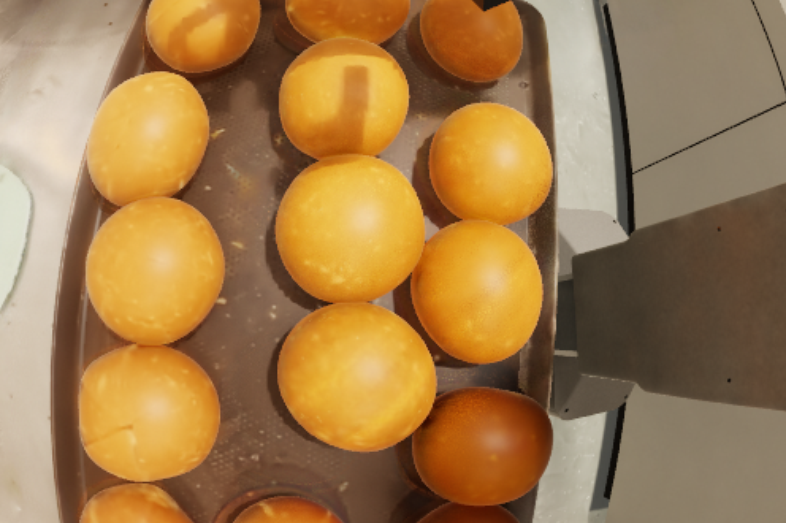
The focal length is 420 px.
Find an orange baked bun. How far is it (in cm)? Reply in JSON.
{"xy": [333, 371], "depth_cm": 23.4}
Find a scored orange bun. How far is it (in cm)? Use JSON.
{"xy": [132, 433], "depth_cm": 20.1}
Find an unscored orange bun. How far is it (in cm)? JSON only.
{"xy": [499, 454], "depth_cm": 24.7}
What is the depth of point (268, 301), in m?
0.29
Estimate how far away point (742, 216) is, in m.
0.27
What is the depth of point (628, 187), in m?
1.36
